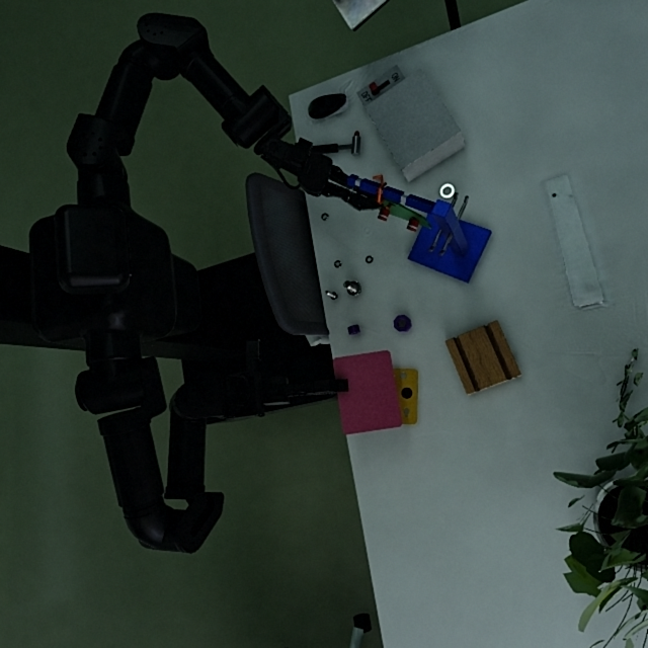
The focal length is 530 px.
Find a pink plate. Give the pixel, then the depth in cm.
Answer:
[367, 413], 115.7 cm

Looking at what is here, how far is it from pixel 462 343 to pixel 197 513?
66.5 centimetres

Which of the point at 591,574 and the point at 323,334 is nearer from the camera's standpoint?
the point at 591,574

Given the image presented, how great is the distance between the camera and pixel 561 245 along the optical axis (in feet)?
3.863

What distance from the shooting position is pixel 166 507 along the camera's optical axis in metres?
1.025

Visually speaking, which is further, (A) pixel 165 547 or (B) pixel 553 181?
(B) pixel 553 181

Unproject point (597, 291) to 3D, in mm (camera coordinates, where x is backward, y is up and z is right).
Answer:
(-1141, 70, 587)

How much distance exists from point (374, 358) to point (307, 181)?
16.13 inches

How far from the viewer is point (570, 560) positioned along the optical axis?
3.199ft

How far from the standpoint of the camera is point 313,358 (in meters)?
1.815

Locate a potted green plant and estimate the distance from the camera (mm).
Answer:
[624, 500], 883 mm

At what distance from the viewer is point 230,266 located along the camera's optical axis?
1.974 metres

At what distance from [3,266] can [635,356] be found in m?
1.251

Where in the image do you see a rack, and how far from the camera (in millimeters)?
[490,350], 1177 millimeters

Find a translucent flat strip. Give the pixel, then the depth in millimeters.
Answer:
(564, 209), 1184 millimeters

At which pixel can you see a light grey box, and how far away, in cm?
(407, 115), 125.8 cm

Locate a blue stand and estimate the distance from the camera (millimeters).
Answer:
(460, 255), 1237 millimeters

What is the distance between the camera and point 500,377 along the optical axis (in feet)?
3.817

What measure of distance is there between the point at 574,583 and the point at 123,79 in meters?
1.308

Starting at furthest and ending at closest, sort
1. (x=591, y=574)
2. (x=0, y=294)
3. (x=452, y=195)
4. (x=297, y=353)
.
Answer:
1. (x=297, y=353)
2. (x=452, y=195)
3. (x=0, y=294)
4. (x=591, y=574)

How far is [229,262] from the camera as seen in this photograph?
6.493 ft

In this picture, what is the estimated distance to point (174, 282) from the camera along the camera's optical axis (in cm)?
118.1

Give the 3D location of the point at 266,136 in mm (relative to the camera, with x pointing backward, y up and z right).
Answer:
(-1131, 399, -121)
